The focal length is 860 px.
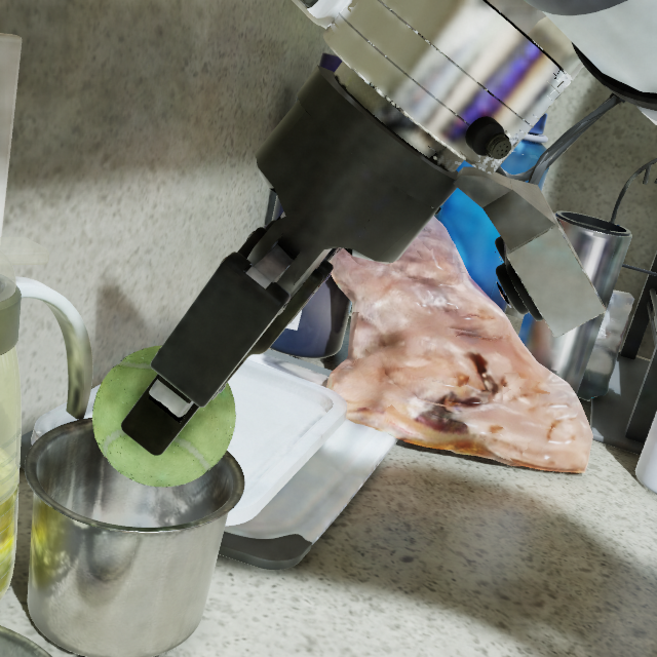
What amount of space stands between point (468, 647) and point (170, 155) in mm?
394

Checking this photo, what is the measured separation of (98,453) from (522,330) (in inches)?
18.13

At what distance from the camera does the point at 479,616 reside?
1.658 ft

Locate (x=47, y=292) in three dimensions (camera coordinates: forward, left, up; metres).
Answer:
(0.412, 0.134, 0.017)

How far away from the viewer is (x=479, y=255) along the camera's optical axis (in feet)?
2.619

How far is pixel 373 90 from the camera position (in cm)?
32.0

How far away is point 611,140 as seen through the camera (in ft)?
3.440

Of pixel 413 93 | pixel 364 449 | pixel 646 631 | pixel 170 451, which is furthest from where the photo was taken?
pixel 364 449

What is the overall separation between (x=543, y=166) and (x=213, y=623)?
30.5 centimetres

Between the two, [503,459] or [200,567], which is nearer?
[200,567]

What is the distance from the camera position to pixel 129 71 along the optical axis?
1.818ft

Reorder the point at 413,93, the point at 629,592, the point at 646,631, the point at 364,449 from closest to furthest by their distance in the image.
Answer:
1. the point at 413,93
2. the point at 646,631
3. the point at 629,592
4. the point at 364,449

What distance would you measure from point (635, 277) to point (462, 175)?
816mm

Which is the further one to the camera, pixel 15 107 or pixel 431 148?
pixel 15 107

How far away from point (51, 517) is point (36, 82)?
0.242 m

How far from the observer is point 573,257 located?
11.62 inches

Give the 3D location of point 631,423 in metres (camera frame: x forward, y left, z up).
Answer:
(0.797, -0.281, -0.088)

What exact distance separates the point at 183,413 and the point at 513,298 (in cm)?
13.9

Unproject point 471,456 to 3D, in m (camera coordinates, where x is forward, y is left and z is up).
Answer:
(0.708, -0.118, -0.105)

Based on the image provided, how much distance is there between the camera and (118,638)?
400 millimetres

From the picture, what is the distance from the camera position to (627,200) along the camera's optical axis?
1058 millimetres

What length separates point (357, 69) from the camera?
309 mm

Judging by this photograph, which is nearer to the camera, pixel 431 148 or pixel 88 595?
pixel 431 148
